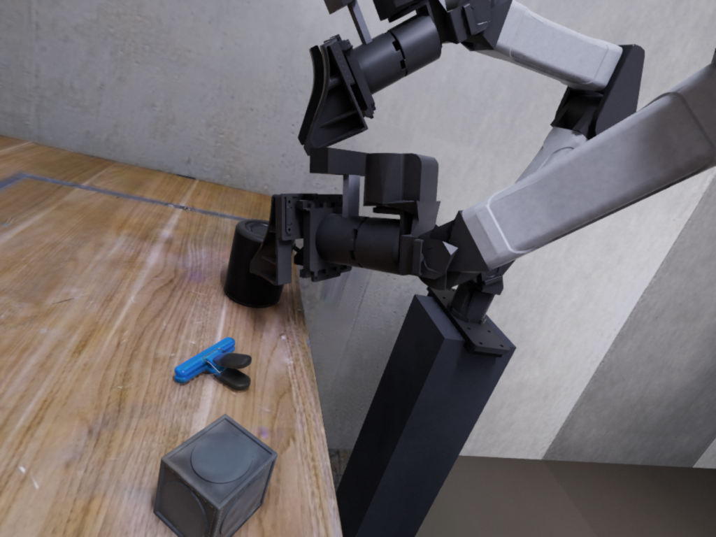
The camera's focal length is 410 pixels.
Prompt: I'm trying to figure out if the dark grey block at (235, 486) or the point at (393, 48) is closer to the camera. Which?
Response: The dark grey block at (235, 486).

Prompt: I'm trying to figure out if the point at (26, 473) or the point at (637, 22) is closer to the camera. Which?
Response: The point at (26, 473).

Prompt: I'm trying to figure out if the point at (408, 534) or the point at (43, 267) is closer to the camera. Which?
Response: The point at (43, 267).

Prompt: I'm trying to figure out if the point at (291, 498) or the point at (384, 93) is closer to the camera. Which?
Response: The point at (291, 498).

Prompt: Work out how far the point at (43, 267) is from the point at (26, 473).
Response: 0.302 m.

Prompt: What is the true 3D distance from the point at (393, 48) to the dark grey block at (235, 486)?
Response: 0.471 m.

